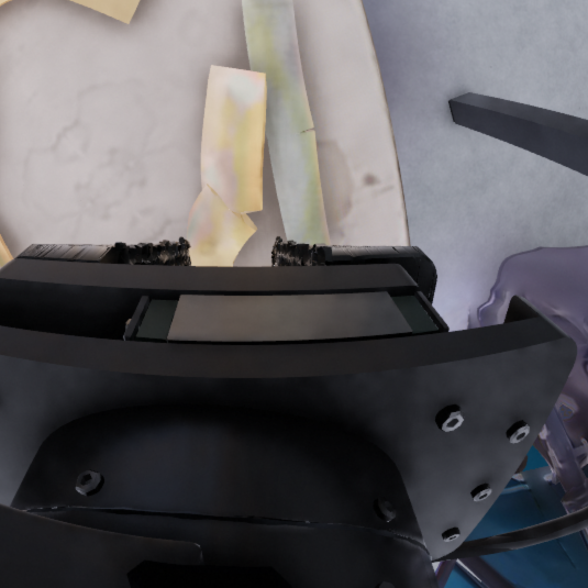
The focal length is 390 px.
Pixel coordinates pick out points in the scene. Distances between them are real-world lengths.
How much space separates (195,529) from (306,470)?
0.01 meters

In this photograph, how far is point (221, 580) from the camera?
0.64 inches

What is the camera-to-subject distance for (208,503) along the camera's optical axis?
30 mm

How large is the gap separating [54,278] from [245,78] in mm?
96

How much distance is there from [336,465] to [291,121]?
4.70 inches

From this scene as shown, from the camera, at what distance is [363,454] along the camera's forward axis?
0.04 metres

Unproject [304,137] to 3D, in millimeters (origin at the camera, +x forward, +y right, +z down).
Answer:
(133, 5, -56)

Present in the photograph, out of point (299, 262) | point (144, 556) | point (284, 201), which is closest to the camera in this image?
point (144, 556)

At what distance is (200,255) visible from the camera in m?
0.16

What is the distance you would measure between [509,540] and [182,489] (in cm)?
11.7

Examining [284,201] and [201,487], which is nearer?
[201,487]

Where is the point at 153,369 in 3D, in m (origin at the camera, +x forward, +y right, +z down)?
(0.039, -0.014, 0.008)

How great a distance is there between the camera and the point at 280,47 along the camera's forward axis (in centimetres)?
11.4

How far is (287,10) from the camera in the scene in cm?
10.7

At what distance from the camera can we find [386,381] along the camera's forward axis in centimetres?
4.2

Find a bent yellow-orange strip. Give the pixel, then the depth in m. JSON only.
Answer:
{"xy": [220, 156], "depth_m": 0.134}

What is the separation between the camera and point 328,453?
40mm

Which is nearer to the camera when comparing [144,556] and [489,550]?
[144,556]
